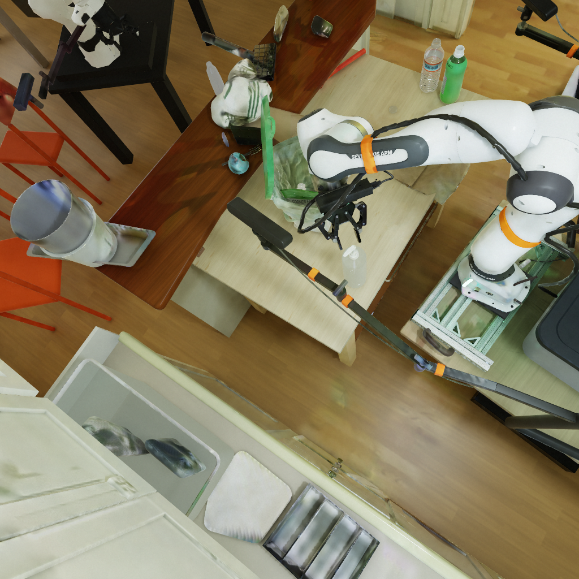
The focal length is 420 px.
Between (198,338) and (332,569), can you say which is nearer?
(332,569)

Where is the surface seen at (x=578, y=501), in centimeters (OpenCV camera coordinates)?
(125.0, 91.7, 183.8)

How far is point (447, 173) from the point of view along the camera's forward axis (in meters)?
1.43

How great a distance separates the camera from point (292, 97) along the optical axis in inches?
57.68

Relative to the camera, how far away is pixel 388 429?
2051 mm

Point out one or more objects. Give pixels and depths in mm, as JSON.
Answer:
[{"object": "orange chair", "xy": [42, 152], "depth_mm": 2239}, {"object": "caddy", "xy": [308, 540], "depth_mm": 1177}, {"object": "green bottle", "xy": [452, 83], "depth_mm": 1423}, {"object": "clear plastic bottle", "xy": [430, 72], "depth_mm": 1452}, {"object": "white towel", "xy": [236, 104], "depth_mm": 1386}, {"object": "open metal container", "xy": [68, 228], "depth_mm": 1153}]

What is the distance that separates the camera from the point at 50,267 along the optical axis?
6.909 ft

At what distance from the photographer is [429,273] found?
2.25 metres

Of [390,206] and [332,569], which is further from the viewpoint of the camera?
[390,206]

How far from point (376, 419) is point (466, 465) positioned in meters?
0.44

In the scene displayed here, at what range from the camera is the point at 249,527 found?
1.21m

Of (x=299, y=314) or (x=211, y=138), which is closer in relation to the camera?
(x=299, y=314)

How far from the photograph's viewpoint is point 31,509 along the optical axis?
637mm

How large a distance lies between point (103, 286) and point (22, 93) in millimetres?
1243

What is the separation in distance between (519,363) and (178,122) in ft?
6.83

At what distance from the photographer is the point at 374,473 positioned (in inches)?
78.85

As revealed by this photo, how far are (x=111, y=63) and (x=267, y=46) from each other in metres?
1.02

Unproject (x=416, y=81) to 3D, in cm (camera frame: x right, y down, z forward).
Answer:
(46.9, -76.8, 156.9)
